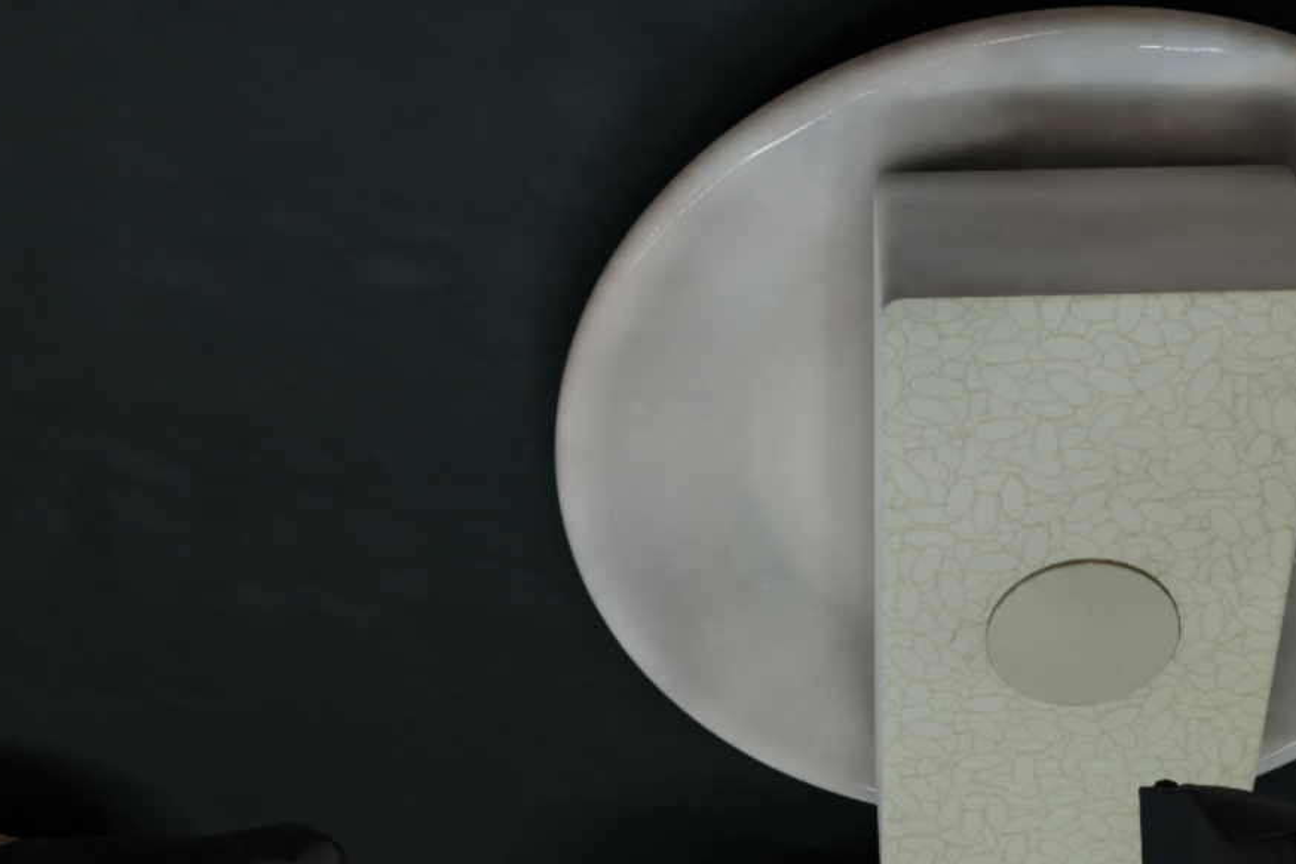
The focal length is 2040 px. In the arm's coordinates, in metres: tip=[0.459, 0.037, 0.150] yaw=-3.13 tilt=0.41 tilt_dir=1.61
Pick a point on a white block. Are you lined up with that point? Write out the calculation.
White block: pixel (1080, 469)
Where the gripper would land: (758, 235)
Offset right in the image ≈ 0.028 m
Offset up in the image ≈ -0.010 m
Image right, in the arm's axes = (cos(yaw), sin(yaw)) = (cos(-3.13), sin(-3.13)) = (-1.000, -0.012)
Image up, in the arm's axes = (-sin(yaw), cos(yaw)) = (0.012, -1.000)
Move = offset right × image right + offset up × image up = 0.028 × (-1.000, -0.012) + (-0.010) × (0.012, -1.000) = (-0.028, 0.010) m
Target = tip + move = (0.459, 0.037) + (-0.028, 0.010) = (0.431, 0.047) m
Length of the move = √((-0.028)² + 0.010²) = 0.030 m
Lined up (within 0.02 m)? 0.030 ≥ 0.02, so no
